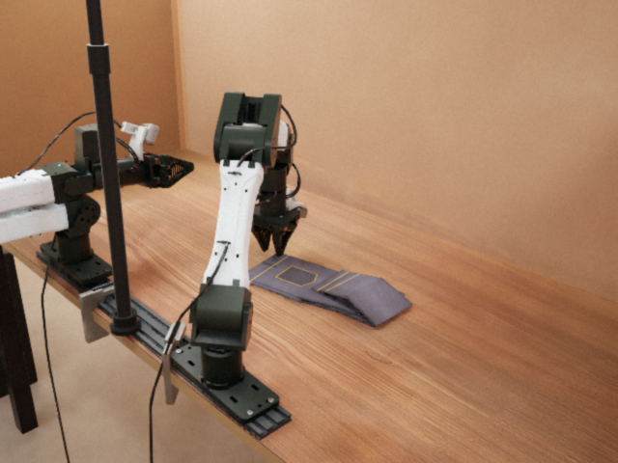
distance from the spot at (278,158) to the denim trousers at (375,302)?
Roughly 0.34 m.

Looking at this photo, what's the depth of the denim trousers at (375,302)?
Roughly 1.16 m.

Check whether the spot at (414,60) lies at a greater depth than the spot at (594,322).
Yes.

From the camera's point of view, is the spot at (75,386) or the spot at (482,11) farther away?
The spot at (75,386).

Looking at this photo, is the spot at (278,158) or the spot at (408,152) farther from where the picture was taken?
The spot at (408,152).

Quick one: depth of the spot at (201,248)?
Roughly 1.40 m.

